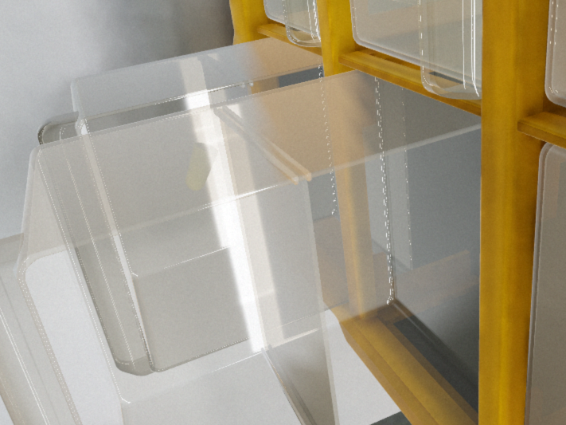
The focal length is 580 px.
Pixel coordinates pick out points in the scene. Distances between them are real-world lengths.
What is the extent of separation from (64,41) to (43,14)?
0.015 metres

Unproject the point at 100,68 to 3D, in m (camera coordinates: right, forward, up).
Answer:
(-0.094, 0.299, 0.074)

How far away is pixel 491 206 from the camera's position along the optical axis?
0.490 ft

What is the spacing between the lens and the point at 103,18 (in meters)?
0.290

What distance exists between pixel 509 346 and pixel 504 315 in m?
0.011

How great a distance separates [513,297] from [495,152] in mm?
42

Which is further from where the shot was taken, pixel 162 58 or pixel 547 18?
pixel 162 58

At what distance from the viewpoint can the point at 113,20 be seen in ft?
0.958

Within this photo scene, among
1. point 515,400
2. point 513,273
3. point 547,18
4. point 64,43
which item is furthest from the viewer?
point 64,43

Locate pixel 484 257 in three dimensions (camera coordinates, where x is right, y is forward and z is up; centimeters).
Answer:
(5.6, 15.9, -1.2)

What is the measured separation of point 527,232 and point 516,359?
0.138ft

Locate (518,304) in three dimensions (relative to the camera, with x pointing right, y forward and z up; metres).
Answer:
(0.065, 0.159, -0.025)

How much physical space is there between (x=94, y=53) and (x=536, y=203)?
0.233 meters

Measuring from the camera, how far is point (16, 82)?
28.8 centimetres

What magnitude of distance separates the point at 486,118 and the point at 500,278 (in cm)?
4.4

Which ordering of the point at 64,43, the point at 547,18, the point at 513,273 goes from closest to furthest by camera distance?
the point at 547,18 → the point at 513,273 → the point at 64,43

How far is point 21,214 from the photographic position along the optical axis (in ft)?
1.031

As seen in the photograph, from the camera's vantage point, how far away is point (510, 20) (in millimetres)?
123

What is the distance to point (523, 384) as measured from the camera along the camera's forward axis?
17.4 centimetres

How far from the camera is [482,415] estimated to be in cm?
18.7

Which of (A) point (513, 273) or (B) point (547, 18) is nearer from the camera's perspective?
(B) point (547, 18)

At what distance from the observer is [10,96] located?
0.949ft

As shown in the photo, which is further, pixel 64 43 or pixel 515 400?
pixel 64 43
